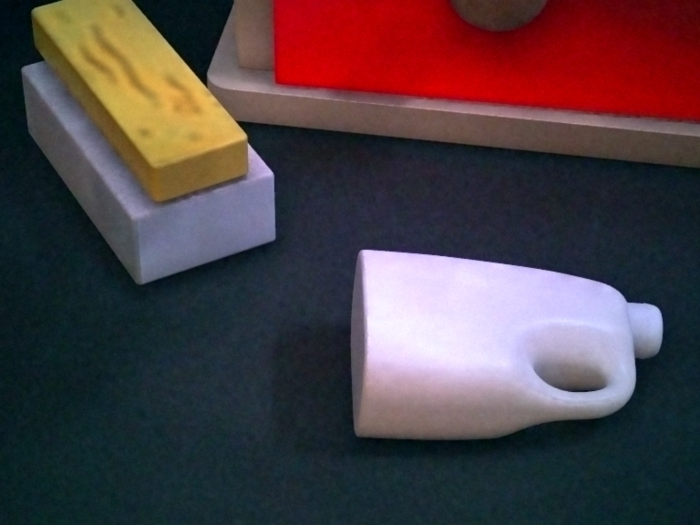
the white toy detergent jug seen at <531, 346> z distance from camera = 44.2 centimeters
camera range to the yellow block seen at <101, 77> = 49.8 centimeters
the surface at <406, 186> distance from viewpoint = 52.0 centimeters
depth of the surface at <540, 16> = 50.9 centimeters
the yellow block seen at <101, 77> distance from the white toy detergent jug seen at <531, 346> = 12.9 centimeters
